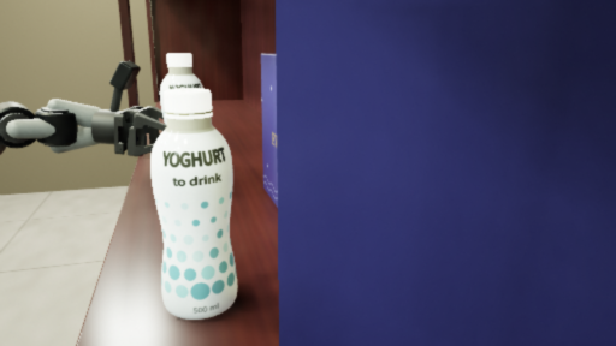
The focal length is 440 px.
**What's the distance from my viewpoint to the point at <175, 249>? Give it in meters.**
0.384

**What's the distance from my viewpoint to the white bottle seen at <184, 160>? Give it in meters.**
0.356

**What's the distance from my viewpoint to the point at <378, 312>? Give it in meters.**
0.260

